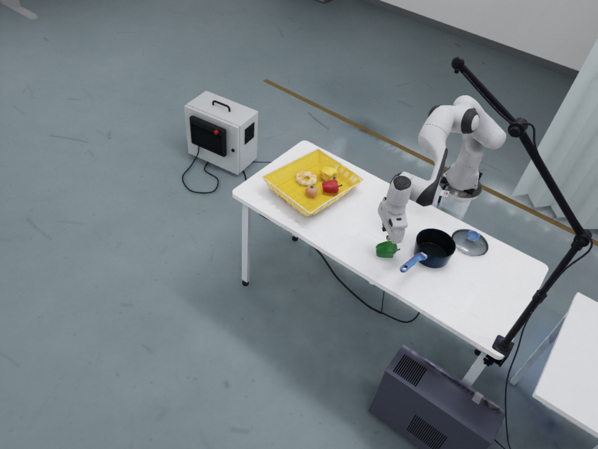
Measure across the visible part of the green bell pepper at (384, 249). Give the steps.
Actual span ~ 11.1 cm
Edge pixels: (376, 249), (400, 249)
Span in pixels = 400 - 376 = 24 px
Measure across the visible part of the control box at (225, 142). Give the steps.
Actual span ~ 51.9 cm
Edge pixels: (187, 141), (256, 143)
Span in pixels = sqrt((256 - 187)**2 + (143 - 141)**2) = 69 px
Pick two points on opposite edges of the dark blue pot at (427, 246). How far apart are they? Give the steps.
Actual span ~ 15.8 cm
Edge pixels: (414, 247), (446, 264)
Span in pixels = sqrt((446 - 414)**2 + (264 - 247)**2) = 36 px
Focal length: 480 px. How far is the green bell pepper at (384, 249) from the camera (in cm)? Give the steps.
Depth = focal length * actual span / span in pixels = 480 * 11.1 / 24 = 222.0 cm
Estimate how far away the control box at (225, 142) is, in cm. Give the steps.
Depth = focal length * actual span / span in pixels = 480 * 51.9 / 69 = 361.0 cm
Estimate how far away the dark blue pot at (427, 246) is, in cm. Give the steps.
Depth = focal length * actual span / span in pixels = 480 * 15.8 / 36 = 210.7 cm
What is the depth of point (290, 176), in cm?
245.3
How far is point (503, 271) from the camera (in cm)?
214.6
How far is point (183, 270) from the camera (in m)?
2.935
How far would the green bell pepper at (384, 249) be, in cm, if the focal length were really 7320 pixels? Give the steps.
Depth = focal length * actual span / span in pixels = 7320 * 11.1 / 24 = 3385.5 cm
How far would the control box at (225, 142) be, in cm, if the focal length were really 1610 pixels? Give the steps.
Depth = focal length * actual span / span in pixels = 1610 * 51.9 / 69 = 1211.0 cm
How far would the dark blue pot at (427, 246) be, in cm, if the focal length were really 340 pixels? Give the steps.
Depth = focal length * actual span / span in pixels = 340 * 15.8 / 36 = 149.2 cm
